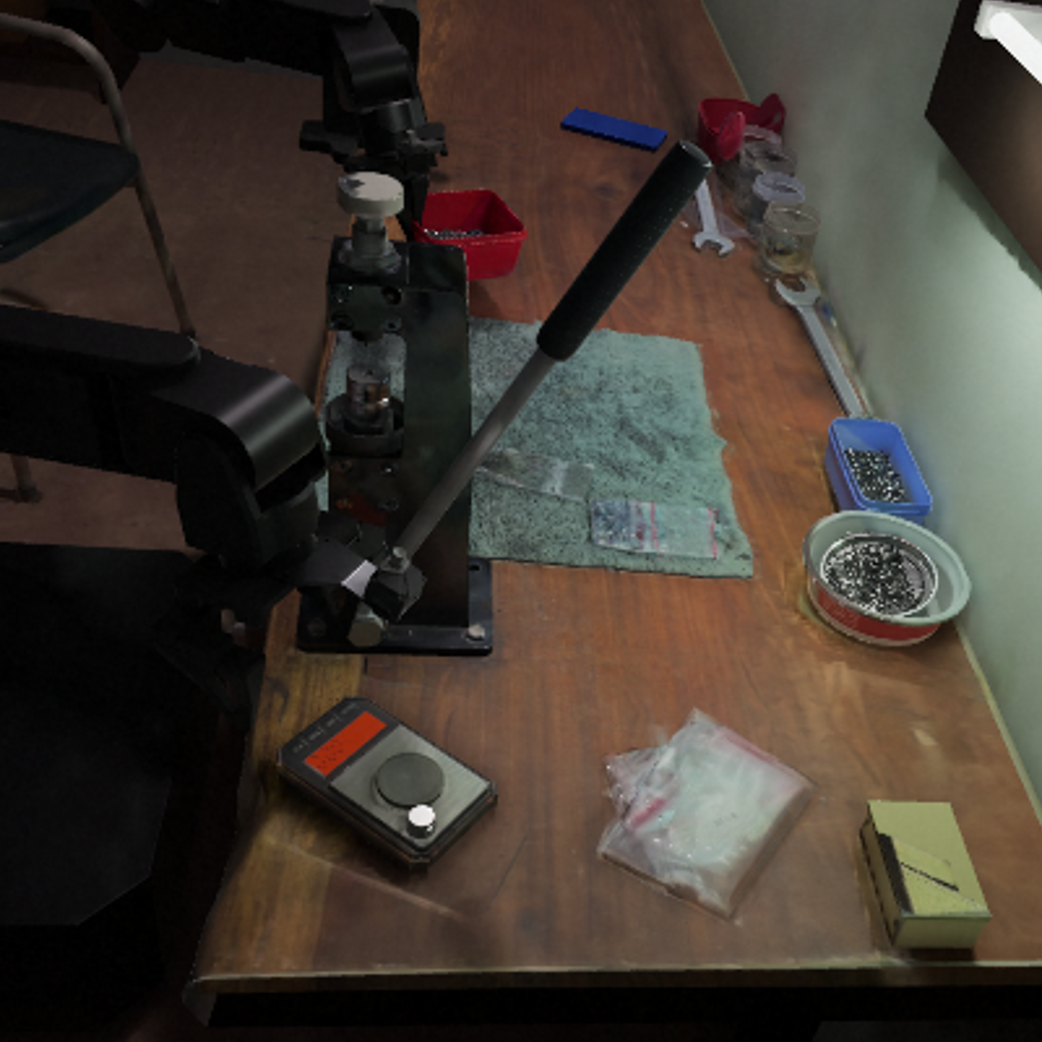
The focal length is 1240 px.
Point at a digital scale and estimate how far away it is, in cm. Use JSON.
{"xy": [376, 798], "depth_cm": 81.8}
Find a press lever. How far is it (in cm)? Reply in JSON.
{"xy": [631, 248], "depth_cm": 73.7}
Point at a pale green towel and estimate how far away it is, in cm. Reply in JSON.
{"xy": [631, 379], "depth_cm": 130.9}
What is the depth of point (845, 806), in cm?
90.3
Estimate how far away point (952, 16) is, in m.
1.21
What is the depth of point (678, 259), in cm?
156.3
